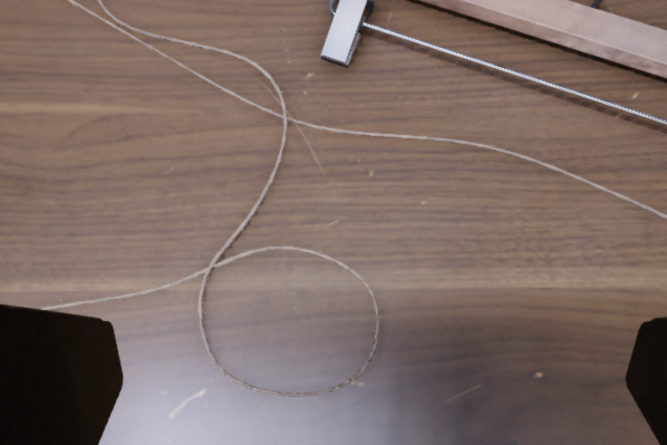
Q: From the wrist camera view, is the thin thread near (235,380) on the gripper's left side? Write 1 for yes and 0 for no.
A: 1
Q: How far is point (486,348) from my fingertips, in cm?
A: ~24.1 centimeters.
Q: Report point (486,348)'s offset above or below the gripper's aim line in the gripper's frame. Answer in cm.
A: 15.3 centimeters down.
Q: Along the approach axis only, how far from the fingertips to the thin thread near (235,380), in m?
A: ~0.158 meters.
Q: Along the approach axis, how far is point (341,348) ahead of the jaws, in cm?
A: ~17.2 centimeters.
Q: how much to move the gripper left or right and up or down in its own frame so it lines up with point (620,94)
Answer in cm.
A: 16.6 centimeters right, then 5.6 centimeters down.
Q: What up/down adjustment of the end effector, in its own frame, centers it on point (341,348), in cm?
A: 15.3 centimeters down.
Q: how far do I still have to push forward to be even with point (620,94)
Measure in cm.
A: ~28.4 centimeters.
